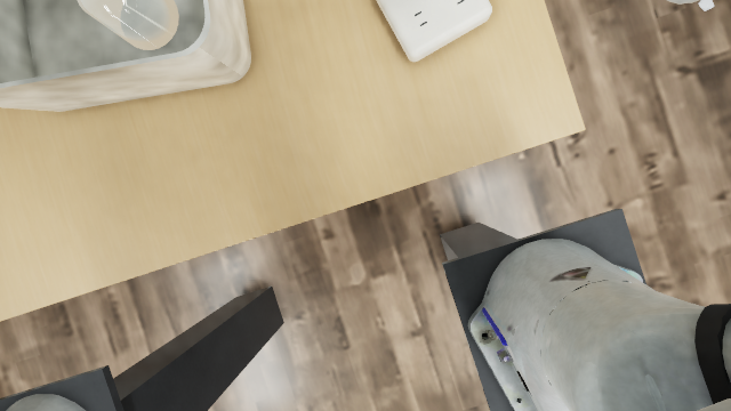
the depth at the surface at (x=664, y=33) (cm)? Answer in JSON.
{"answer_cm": 120.1}
Give me the depth of the surface at (x=360, y=24). Answer in cm. Answer in JSON.
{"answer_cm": 51.0}
what's the gap in depth from the surface at (x=234, y=38) to the surface at (x=193, y=356)
Answer in cm. Answer in JSON.
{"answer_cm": 35.4}
Which is the more faraway one, the surface at (x=328, y=246) or the surface at (x=158, y=222)? Answer in JSON.
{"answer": "surface at (x=328, y=246)"}
Tell me the distance from the viewpoint to the surface at (x=265, y=170). Answer in cm. Answer in JSON.
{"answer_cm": 52.5}
How far is it from the surface at (x=234, y=38) over to the surface at (x=328, y=246) (cm)? Answer in JSON.
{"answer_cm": 89.8}
Estimate how far the surface at (x=193, y=356) lies from the surface at (x=360, y=24) in the physical scene. Answer in cm. Answer in JSON.
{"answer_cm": 63.6}
